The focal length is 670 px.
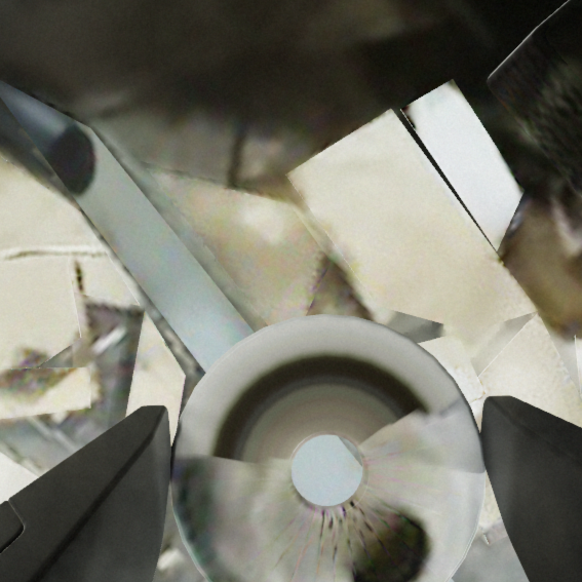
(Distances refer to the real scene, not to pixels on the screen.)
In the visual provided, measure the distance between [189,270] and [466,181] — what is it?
0.283 ft

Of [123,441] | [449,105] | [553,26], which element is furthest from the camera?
[449,105]

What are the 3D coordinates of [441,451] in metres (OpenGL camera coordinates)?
(0.024, -0.026, -0.109)

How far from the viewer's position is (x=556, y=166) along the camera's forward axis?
0.681ft

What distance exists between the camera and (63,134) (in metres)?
0.201

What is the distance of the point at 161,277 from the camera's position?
201 millimetres

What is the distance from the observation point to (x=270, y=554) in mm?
107

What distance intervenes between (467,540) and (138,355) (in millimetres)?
120

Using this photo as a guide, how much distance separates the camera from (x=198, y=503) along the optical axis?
10.7 cm

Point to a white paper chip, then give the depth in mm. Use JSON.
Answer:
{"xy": [444, 114], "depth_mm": 199}

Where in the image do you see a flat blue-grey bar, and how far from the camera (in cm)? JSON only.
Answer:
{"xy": [181, 271], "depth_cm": 20.2}

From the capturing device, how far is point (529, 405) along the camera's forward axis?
10.2 centimetres

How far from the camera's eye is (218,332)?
20.2 cm

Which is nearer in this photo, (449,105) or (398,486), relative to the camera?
(398,486)

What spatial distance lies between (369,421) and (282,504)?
0.019 m

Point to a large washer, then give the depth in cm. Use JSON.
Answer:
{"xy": [384, 384], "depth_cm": 11.0}

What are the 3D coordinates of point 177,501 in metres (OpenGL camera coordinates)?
(-0.018, -0.033, -0.107)

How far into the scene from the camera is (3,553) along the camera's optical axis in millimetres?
63

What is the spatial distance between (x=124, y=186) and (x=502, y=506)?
0.144m

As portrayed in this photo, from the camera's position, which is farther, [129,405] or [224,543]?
[129,405]
